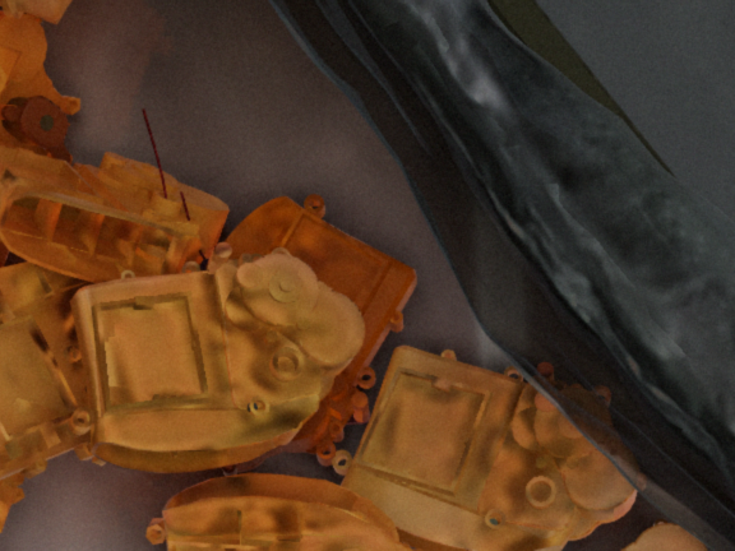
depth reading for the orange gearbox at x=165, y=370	33.9 in
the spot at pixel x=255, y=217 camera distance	36.5 in
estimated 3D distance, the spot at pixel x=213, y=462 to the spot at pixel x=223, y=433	1.0 in
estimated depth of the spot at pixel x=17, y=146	37.4 in
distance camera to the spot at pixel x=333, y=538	34.1 in
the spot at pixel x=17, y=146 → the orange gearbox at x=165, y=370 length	5.4 in
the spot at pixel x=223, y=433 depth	33.6 in
